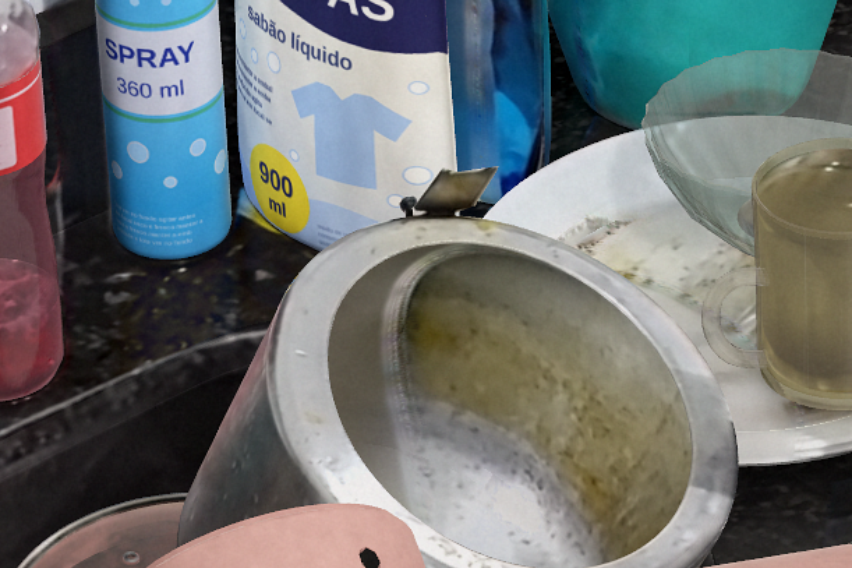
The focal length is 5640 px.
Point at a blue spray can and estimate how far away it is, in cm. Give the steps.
Location: (158, 140)
Edge pixels: (104, 131), (225, 123)
Apparent size = sqrt((225 - 104)^2 + (131 - 123)^2) = 121 px
Actual size ≈ 5.5 cm
Distance from the camera = focal length * actual size / apparent size = 5640 * 5.5 / 121 = 256.4 cm
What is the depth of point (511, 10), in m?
2.533
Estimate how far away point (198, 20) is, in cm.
251.2
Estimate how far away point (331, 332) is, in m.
2.370
